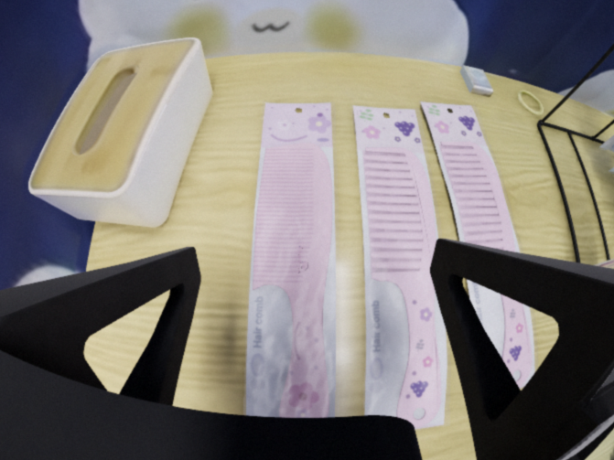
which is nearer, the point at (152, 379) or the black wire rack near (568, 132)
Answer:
point at (152, 379)
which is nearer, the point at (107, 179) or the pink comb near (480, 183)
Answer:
point at (107, 179)
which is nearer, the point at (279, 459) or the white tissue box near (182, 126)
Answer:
point at (279, 459)
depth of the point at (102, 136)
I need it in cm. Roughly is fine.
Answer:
17
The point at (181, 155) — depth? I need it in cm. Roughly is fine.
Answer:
22
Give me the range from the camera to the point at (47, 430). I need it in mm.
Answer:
15
